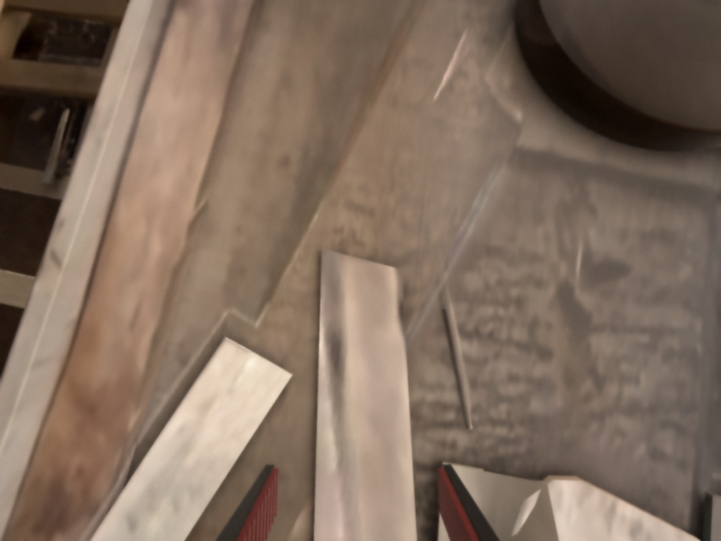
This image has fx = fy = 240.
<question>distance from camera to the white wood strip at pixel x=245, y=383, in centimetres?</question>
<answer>Somewhere near 17.1 cm.</answer>
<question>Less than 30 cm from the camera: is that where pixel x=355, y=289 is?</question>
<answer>Yep</answer>
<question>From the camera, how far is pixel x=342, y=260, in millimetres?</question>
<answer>That's 182 mm.</answer>
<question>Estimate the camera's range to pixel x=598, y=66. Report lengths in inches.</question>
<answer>Somewhere near 6.6 in.</answer>
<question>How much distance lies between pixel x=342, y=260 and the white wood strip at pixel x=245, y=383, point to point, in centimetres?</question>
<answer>11.0 cm</answer>
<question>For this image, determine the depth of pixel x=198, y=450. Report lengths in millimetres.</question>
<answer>Close to 164 mm.</answer>
